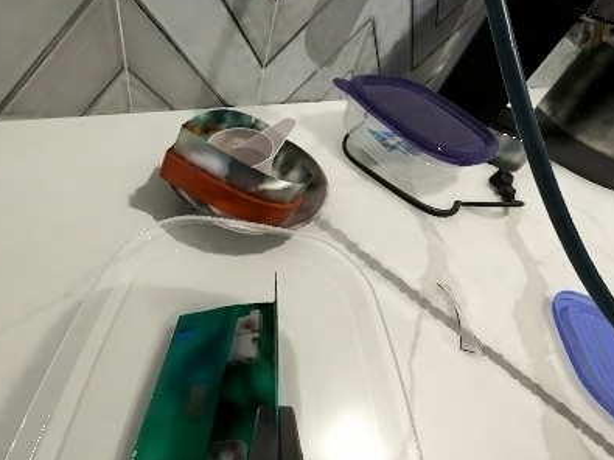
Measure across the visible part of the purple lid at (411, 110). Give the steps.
Actual span ~ 17.1 cm
Opposite edges: (357, 74), (487, 161)
Span in the image = sqrt((487 - 357)**2 + (161 - 74)**2) = 156 px
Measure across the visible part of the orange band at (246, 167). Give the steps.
Actual span ~ 9.3 cm
Opposite edges: (178, 134), (301, 195)
Span in the image = sqrt((301 - 178)**2 + (195 - 134)**2) = 137 px
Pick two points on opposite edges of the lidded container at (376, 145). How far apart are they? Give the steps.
Actual span ~ 13.6 cm
Opposite edges: (343, 118), (445, 178)
Span in the image = sqrt((445 - 343)**2 + (178 - 118)**2) = 118 px
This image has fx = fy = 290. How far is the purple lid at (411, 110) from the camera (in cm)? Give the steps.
Distance = focal length * actual span / span in the image = 290 * 17.1 / 156 = 31.8 cm
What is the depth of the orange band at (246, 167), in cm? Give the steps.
Distance = focal length * actual span / span in the image = 290 * 9.3 / 137 = 19.7 cm
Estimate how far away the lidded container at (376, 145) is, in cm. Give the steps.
Distance = focal length * actual span / span in the image = 290 * 13.6 / 118 = 33.4 cm
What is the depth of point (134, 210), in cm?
21.5
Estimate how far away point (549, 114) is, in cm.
48.2
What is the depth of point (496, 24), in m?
0.16
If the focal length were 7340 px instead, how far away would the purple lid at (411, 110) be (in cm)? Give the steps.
Distance = focal length * actual span / span in the image = 7340 * 17.1 / 156 = 804.6 cm
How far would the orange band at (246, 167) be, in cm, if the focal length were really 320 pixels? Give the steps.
Distance = focal length * actual span / span in the image = 320 * 9.3 / 137 = 21.7 cm
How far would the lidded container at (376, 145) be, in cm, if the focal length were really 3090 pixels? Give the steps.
Distance = focal length * actual span / span in the image = 3090 * 13.6 / 118 = 356.1 cm
